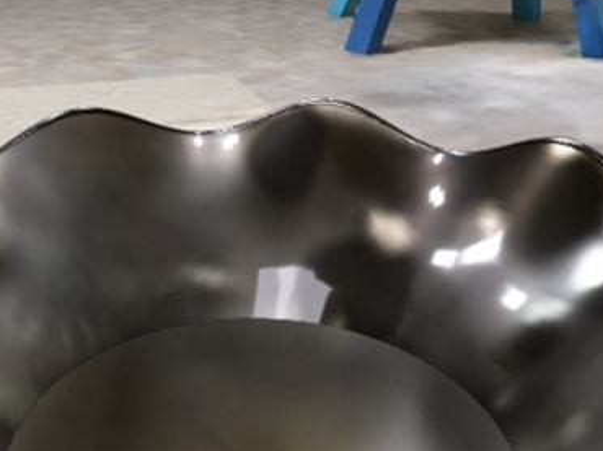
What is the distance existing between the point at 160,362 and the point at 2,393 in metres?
0.022

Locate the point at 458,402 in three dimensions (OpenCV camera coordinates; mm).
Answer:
(18, 20, 85)

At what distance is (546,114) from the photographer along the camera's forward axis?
1.317m

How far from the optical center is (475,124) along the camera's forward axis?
1.246 meters

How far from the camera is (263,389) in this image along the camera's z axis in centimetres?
9.9

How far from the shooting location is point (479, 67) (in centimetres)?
164.4

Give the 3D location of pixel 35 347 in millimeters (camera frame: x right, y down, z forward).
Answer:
(-30, 14, 82)

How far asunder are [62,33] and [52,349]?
75.73 inches

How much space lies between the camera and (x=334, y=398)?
0.318 ft

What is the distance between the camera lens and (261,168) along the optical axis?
0.106 m

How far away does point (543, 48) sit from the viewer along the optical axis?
1.866 m

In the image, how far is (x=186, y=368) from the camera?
95mm

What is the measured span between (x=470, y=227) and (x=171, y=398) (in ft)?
0.144

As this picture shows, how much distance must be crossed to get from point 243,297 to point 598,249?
0.043 meters

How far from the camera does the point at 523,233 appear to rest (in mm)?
92

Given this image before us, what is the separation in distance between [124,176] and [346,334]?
3.6 cm

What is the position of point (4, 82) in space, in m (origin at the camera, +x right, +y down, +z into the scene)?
(-0.559, -0.268, 1.391)
